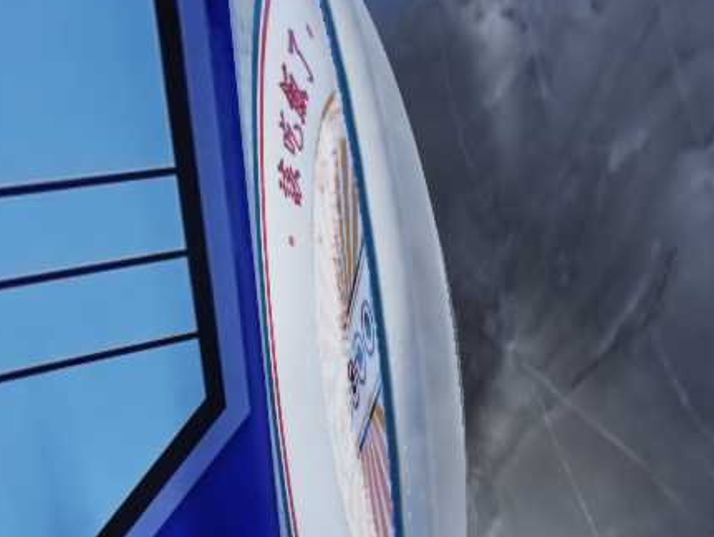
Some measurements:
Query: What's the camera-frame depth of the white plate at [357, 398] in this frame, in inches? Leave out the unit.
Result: 6.5
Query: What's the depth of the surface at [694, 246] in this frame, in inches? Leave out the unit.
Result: 4.1
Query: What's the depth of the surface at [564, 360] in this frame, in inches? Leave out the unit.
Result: 5.2
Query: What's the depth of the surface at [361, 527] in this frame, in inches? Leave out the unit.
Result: 6.9
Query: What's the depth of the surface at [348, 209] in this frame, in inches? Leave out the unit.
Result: 6.1
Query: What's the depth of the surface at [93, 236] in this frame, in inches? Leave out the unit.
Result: 11.5
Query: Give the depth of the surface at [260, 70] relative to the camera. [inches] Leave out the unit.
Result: 7.8
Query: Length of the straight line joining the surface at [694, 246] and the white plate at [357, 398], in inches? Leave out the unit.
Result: 3.3
